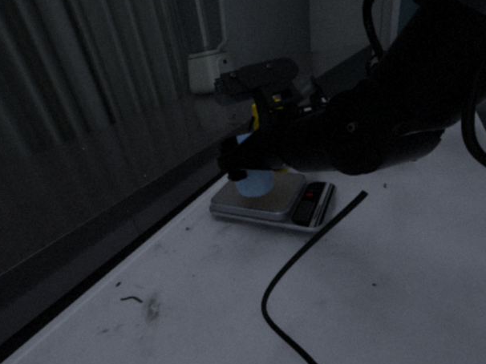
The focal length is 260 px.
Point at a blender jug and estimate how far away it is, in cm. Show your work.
Pixel: (212, 26)
Opposite edges: (180, 19), (225, 9)
Apparent span = sqrt((225 - 180)^2 + (19 - 9)^2) = 46 px
True span ≈ 20.4 cm
Distance from the camera = focal length * true span / apparent span = 260 * 20.4 / 46 = 115.3 cm
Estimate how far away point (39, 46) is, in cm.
81.0
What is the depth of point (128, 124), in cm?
95.1
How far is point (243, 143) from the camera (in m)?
0.311
